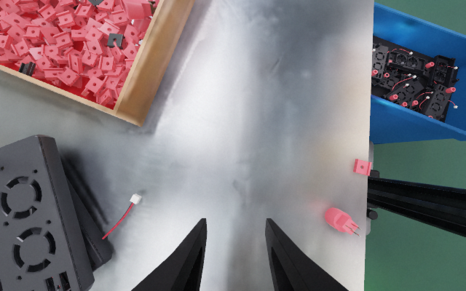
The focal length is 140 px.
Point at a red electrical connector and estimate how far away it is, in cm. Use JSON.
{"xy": [345, 221], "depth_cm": 12.3}
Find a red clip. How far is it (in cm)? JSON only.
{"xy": [62, 15], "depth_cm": 14.9}
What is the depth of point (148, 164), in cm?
14.9
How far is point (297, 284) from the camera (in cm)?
5.1
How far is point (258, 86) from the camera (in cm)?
15.6
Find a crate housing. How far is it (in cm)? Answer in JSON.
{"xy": [435, 70], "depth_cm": 56.5}
